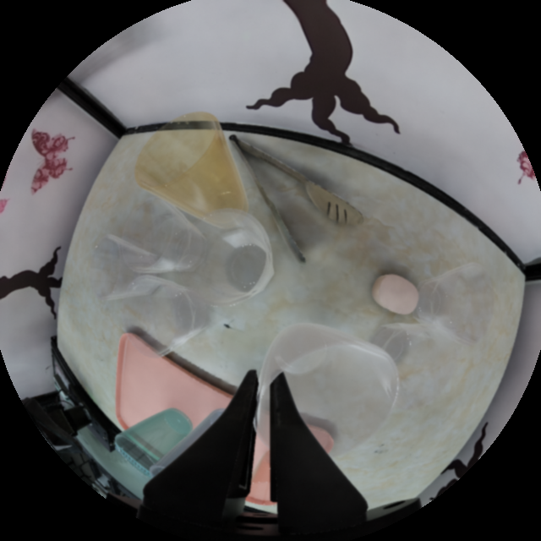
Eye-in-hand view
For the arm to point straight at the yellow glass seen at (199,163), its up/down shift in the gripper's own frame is 11 cm up.
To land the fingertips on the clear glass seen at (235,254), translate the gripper 4 cm to the left, 1 cm up and 16 cm forward.
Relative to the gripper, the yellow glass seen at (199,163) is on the left.
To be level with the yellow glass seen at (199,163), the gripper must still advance 7 cm.
